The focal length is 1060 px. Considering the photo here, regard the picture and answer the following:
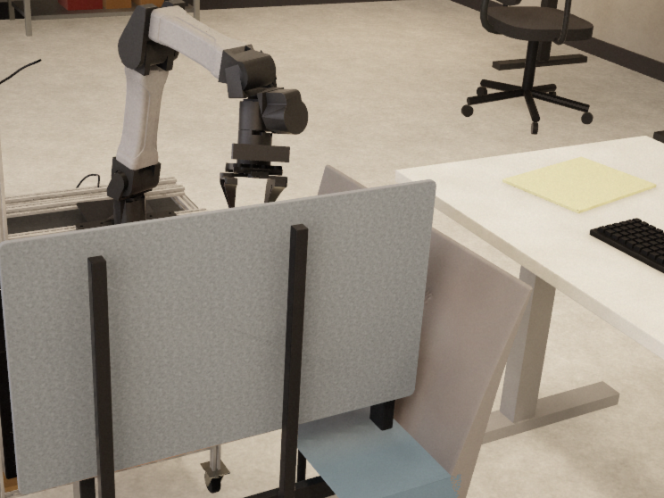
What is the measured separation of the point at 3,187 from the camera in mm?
1967

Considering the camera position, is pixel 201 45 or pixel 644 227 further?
pixel 644 227

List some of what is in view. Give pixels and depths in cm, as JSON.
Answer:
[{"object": "computer keyboard", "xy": [643, 245], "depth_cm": 200.2}]

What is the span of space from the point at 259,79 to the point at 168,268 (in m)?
0.398

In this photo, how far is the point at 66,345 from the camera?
1478mm

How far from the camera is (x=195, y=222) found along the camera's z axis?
149.8 centimetres

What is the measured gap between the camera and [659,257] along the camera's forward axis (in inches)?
76.87

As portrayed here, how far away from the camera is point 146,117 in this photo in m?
1.950

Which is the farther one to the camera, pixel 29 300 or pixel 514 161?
pixel 514 161

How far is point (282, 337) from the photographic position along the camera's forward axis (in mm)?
1654

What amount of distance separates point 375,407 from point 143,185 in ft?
1.998

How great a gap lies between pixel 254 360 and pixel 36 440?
34.2 cm

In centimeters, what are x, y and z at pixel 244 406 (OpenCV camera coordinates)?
(-13.7, 24.8, 167.3)

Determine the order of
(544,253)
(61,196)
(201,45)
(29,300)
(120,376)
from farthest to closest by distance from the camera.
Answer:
(61,196)
(544,253)
(201,45)
(120,376)
(29,300)

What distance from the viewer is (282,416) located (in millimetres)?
1715

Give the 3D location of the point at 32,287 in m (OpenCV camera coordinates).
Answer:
(-0.397, 0.052, 1.419)

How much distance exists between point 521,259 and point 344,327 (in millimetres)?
455

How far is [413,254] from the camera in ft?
5.626
